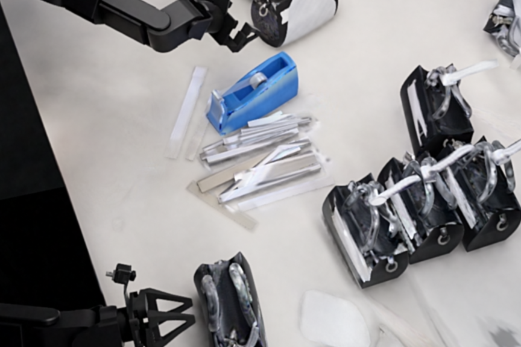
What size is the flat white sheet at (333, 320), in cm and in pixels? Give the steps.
True span ≈ 13.8 cm
Opposite edges: (299, 311), (368, 330)
Span in the image = √((368 − 299)² + (330 − 311)²) = 72 px
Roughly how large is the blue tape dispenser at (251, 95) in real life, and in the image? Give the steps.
True span ≈ 23.0 cm
Opposite edges: (209, 120), (297, 69)
Span in the image = √((297 − 209)² + (120 − 69)²) = 102 px
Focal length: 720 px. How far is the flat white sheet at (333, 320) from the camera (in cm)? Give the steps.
Distance from the camera = focal length × true span ÷ span in the image = 720 × 13.8 ÷ 72 = 138.0 cm
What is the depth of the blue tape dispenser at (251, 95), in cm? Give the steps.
Distance from the camera = focal length × true span ÷ span in the image = 720 × 23.0 ÷ 102 = 162.4 cm
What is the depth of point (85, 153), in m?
1.610
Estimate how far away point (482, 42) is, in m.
1.779
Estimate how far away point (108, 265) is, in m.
1.474
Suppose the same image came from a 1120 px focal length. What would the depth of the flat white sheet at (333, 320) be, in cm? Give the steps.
Distance from the camera = focal length × true span ÷ span in the image = 1120 × 13.8 ÷ 72 = 214.7 cm
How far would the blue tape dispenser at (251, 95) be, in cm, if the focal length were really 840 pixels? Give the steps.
Distance from the camera = focal length × true span ÷ span in the image = 840 × 23.0 ÷ 102 = 189.4 cm
